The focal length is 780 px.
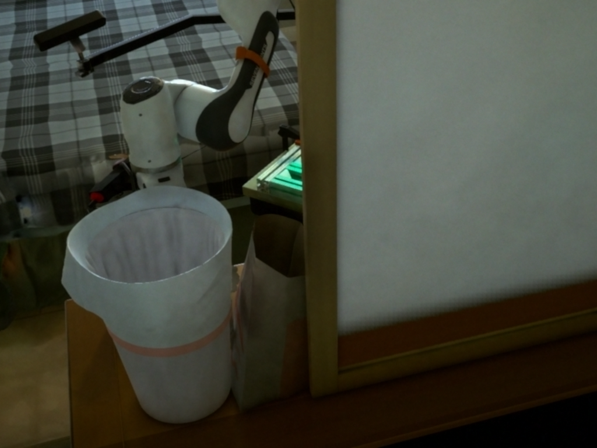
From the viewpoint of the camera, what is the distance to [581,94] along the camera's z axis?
108.5cm

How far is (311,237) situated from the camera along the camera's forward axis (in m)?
1.102

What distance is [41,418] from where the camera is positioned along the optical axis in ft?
8.156

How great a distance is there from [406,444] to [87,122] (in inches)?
72.37

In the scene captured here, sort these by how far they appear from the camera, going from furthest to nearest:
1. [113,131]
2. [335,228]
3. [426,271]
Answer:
[113,131] → [426,271] → [335,228]

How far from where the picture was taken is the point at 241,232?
291.0 cm

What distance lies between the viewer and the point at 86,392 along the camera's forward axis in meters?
1.359

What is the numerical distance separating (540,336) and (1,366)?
1.967 metres

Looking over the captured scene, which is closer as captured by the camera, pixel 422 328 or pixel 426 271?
pixel 426 271

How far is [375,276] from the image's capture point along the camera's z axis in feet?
3.920

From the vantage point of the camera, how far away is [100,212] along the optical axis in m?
1.222

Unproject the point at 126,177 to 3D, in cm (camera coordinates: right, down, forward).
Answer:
(-30.3, -8.2, 138.4)

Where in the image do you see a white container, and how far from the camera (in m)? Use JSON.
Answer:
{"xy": [182, 350], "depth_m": 1.175}

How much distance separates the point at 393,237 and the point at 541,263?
287mm

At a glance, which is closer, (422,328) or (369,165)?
(369,165)

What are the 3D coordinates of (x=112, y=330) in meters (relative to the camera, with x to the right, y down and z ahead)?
(-0.280, 0.160, 1.181)

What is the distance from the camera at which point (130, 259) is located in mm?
1281

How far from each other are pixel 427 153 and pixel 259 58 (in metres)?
0.393
